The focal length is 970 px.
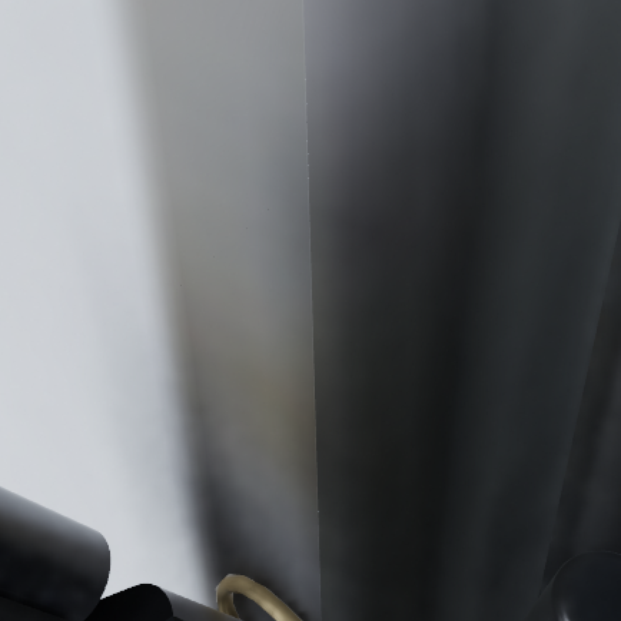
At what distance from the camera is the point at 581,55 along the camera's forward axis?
83 mm

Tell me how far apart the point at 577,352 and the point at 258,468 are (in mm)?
41

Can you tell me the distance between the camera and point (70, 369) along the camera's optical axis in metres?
0.142

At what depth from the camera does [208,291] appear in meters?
0.103

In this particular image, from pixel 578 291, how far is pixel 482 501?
0.090ft

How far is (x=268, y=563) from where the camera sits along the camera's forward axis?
127 millimetres

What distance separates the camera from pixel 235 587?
5.19 inches

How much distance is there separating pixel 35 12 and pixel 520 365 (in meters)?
0.062

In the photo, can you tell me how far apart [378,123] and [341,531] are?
53 millimetres

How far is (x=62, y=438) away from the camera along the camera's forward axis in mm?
160

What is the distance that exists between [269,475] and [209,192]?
38 mm

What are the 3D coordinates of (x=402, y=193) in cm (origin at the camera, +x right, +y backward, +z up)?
(0.7, -7.7, 0.9)

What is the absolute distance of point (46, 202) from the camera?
12.0 cm

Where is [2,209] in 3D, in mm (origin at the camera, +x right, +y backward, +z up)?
(-41, -130, 13)

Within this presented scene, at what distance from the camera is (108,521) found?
16.5cm

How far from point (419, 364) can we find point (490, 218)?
15 millimetres

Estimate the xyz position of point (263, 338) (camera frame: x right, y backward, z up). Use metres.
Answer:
(-0.005, -0.100, -0.003)

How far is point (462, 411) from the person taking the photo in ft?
0.320
